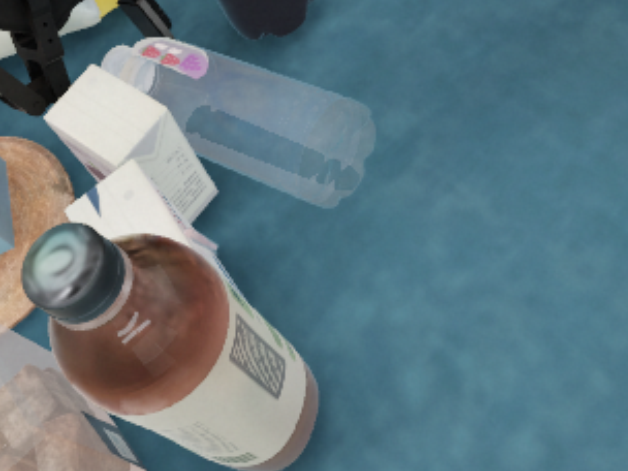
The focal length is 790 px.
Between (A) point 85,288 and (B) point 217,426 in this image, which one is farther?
(B) point 217,426

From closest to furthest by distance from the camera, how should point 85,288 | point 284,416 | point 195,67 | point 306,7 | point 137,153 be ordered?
point 85,288, point 284,416, point 137,153, point 195,67, point 306,7

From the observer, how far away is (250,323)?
0.307m

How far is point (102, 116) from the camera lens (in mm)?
412

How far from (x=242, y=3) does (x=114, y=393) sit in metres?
0.287

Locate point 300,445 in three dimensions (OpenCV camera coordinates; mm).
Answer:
(-7, 100, 381)

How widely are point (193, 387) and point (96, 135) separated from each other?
0.187 m

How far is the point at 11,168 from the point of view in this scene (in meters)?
0.519

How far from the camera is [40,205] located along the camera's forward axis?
499 millimetres

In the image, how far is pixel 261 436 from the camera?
338 millimetres

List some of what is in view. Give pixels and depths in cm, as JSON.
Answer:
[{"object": "brown bottle", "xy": [168, 327], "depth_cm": 25.7}, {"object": "clear bottle", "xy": [277, 116], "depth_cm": 41.3}]

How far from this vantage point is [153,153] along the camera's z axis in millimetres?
413

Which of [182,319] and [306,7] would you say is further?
[306,7]

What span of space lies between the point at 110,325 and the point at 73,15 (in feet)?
1.163

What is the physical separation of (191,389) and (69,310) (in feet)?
0.189

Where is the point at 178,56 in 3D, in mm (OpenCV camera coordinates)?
(-78, -103, 450)

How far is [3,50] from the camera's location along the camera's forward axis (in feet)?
1.791

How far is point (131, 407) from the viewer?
268 millimetres
